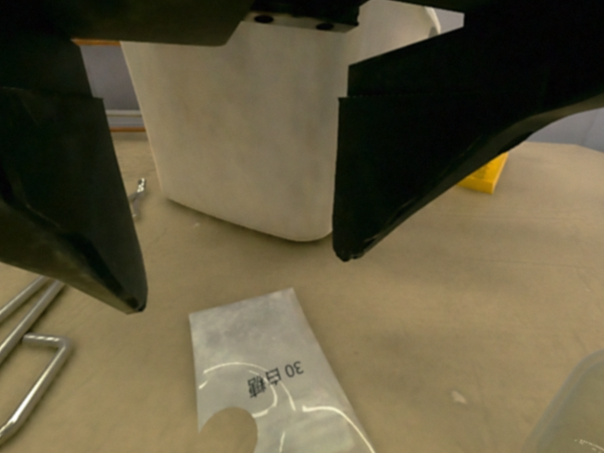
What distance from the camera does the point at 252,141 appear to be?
0.620 ft

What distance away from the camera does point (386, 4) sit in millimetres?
164

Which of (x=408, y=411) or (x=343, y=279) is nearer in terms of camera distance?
(x=408, y=411)

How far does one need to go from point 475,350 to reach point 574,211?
272mm

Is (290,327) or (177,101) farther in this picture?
(177,101)

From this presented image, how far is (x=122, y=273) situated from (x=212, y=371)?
0.076 m

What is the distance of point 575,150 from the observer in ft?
1.867

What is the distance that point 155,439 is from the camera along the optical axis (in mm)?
112

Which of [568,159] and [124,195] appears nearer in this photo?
[124,195]

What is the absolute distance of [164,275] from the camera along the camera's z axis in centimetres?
18.8

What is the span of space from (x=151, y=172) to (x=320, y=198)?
0.823ft

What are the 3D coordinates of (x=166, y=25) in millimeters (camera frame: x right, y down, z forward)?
(-32, -49, 65)

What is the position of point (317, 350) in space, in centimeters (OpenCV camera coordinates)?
(0.8, 5.8, 14.1)

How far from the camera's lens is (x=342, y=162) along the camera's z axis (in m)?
0.110

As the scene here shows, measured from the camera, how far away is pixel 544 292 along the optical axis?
188 mm

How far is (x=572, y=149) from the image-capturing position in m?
0.575

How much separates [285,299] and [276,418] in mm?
62

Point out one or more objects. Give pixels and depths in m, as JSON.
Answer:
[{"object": "sugar packet", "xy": [301, 385], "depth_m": 0.125}]
